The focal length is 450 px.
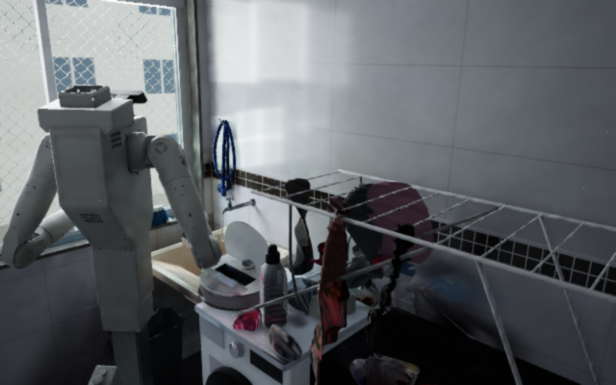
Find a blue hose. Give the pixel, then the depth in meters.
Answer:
[226, 144], 2.596 meters

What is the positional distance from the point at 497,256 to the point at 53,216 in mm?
1782

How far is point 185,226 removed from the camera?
166.5 centimetres

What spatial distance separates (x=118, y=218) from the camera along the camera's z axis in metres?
1.67

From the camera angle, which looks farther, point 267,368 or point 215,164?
point 215,164

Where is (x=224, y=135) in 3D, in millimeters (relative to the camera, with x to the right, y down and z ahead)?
(-475, -327, 2581)

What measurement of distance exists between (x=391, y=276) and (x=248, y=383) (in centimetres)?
85.6

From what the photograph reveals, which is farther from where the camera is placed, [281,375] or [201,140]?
[201,140]

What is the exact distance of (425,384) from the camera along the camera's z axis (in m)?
1.45

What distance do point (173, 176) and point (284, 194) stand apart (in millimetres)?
791

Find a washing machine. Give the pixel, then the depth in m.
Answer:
(209,327), 1.911 m

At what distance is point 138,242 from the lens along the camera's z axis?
1842 mm

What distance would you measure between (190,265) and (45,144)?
1.10m

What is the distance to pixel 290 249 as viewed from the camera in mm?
1543

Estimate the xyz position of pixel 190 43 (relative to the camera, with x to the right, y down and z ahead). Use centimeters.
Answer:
(-66.7, -84.1, 256.1)

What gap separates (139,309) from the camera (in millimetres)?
1898

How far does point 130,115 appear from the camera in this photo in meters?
1.64

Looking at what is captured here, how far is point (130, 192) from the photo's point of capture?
175.6 cm

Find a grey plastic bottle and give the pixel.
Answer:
[270, 271]

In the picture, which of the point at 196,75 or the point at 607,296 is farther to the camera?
the point at 196,75
